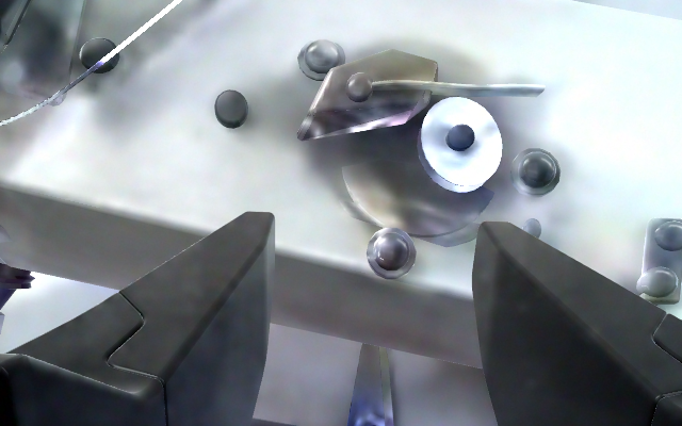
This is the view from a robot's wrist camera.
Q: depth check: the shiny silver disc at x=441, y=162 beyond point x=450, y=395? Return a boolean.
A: false
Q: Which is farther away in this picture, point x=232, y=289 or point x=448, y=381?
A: point x=448, y=381
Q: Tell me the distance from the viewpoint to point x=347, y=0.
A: 198 mm
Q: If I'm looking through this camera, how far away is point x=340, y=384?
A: 397 mm
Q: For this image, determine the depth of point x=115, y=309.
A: 73 mm
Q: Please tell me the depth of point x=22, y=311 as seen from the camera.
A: 400 mm
